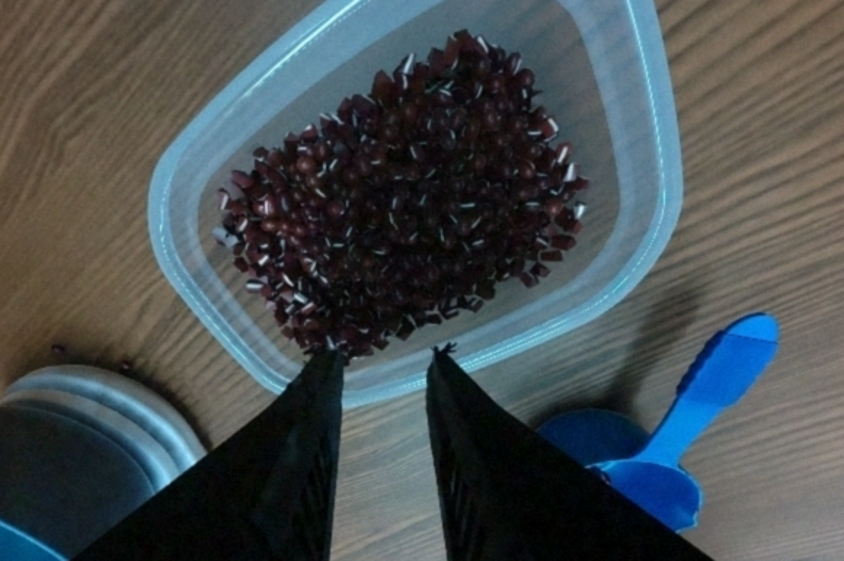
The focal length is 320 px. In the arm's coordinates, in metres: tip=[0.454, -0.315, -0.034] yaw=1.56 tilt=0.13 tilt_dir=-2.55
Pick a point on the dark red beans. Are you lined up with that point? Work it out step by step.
Dark red beans: at (347, 310)
Going straight down, the gripper lands at: (394, 306)
Gap right in the picture ≈ -0.024 m
Gap up in the picture ≈ -0.007 m
Picture right, in the arm's axes = (cos(yaw), sin(yaw)) = (cos(1.56), sin(1.56)) = (0.011, 1.000)
Picture up, in the arm's axes = (-sin(yaw), cos(yaw)) = (-1.000, 0.011)
Move = gap right × picture right + gap up × picture up = -0.024 × (0.011, 1.000) + (-0.007) × (-1.000, 0.011) = (0.007, -0.024) m
New position = tip + move = (0.454, -0.315) + (0.007, -0.024) = (0.461, -0.339) m
Distance to move = √(0.007² + (-0.024)²) = 0.025 m
Lined up (within 0.02 m)? 0.025 ≥ 0.02, so no
